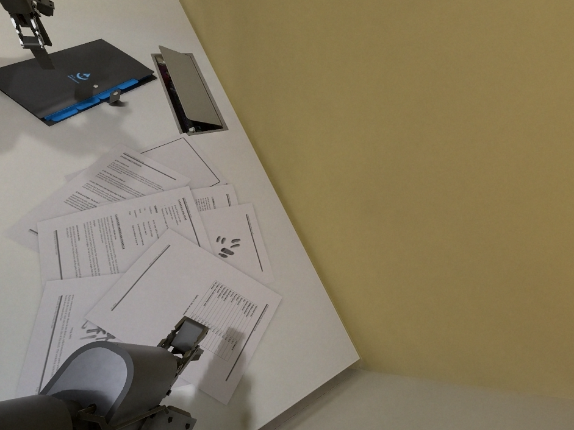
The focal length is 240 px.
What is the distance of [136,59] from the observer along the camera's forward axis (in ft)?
2.656

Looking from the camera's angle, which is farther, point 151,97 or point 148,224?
point 151,97

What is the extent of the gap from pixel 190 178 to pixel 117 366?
53.6 centimetres

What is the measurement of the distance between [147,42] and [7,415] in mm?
1103

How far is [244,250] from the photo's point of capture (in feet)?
1.874

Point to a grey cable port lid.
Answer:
(191, 106)

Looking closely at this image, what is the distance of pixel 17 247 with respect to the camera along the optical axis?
47.9 cm

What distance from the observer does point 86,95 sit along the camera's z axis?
26.47 inches

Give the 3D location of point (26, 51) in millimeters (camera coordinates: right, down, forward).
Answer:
(-768, -482, 721)

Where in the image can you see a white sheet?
[93, 187]

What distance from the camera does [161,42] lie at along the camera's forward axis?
88.2 cm

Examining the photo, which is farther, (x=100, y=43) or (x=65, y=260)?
(x=100, y=43)

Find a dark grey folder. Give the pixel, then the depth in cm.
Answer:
(39, 91), 64.6 cm

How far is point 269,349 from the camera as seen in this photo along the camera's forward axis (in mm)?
487

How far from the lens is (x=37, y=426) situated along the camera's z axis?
0.347 feet

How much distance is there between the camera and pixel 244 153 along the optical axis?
0.717 meters

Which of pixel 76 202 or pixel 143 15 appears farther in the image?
pixel 143 15

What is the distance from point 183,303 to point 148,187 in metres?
0.298

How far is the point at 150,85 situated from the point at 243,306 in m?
0.736

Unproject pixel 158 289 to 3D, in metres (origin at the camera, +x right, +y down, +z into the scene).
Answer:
(-0.256, 0.147, 0.486)
